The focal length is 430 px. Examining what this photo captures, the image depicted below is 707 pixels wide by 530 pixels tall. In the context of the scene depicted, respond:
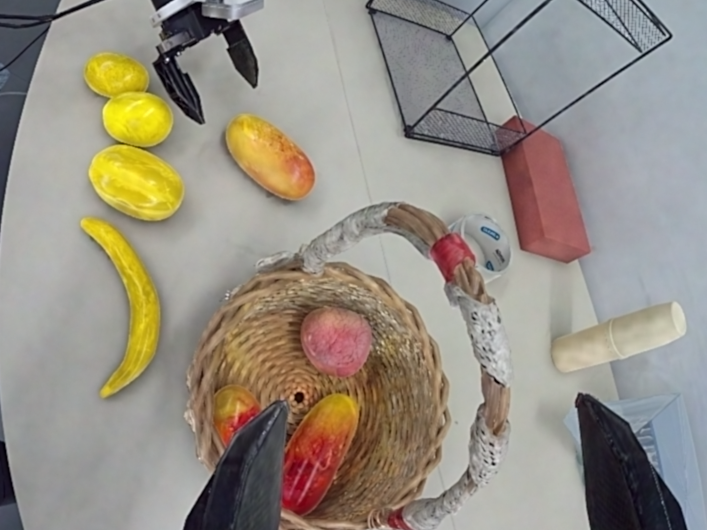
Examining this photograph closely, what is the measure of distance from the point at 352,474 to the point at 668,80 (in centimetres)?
71.7

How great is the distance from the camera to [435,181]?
22.69 inches

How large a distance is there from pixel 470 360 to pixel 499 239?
0.537 feet

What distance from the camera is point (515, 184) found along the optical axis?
635 mm

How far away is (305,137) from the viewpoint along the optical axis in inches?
19.75

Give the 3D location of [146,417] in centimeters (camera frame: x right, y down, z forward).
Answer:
(-17.4, 12.0, 31.5)

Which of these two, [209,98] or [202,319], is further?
[209,98]

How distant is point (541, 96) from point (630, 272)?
38.1cm

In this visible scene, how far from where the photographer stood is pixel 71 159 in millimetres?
361

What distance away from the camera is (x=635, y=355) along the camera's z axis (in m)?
0.600

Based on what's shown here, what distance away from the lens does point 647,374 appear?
1.899 feet

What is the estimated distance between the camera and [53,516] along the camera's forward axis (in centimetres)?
24.6

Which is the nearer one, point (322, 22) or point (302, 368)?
point (302, 368)

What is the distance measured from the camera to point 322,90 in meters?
0.546

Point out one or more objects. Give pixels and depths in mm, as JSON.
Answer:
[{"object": "yellow red mango", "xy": [244, 135], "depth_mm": 413}, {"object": "yellow fruit", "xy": [125, 180], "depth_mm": 337}, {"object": "red box", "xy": [542, 206], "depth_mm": 588}, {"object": "pink peach", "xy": [346, 338], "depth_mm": 344}, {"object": "black wire rack", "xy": [443, 106], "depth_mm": 648}]

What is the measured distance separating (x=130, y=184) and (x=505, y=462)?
492mm

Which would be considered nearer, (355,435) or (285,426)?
(285,426)

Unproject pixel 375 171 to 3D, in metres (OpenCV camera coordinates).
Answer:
(0.026, -0.116, 0.532)
